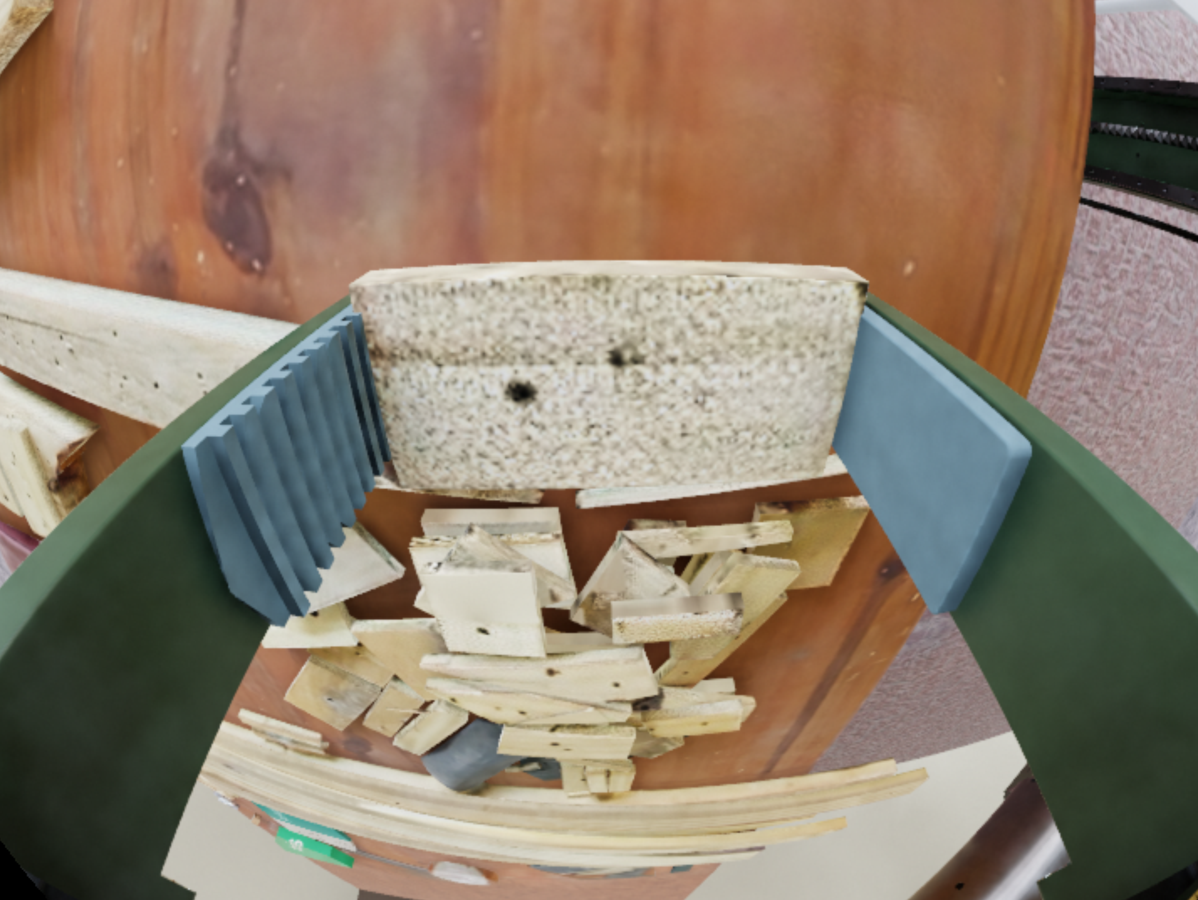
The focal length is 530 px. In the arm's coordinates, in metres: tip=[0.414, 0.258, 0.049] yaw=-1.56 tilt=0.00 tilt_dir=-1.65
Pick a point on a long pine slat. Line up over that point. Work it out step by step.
Long pine slat: pixel (754, 810)
Going straight down, the gripper lands at: (608, 252)
Gap right in the image ~ 0.114 m
Gap up in the image ~ -0.414 m
Image right, in the arm's axes = (cos(yaw), sin(yaw)) = (cos(-1.56), sin(-1.56)) = (0.011, -1.000)
Image up, in the arm's axes = (-sin(yaw), cos(yaw)) = (1.000, 0.011)
Move = gap right * image right + gap up * image up = 0.114 * (0.011, -1.000) + (-0.414) * (1.000, 0.011) = (-0.413, -0.119) m
Goal = tip + move = (0.414, 0.258) + (-0.413, -0.119) = (0.001, 0.139) m
Length of the move = sqrt((-0.413)**2 + (-0.119)**2) = 0.430 m
Lined up already (within 0.02 m)? 0.430 >= 0.02, so no
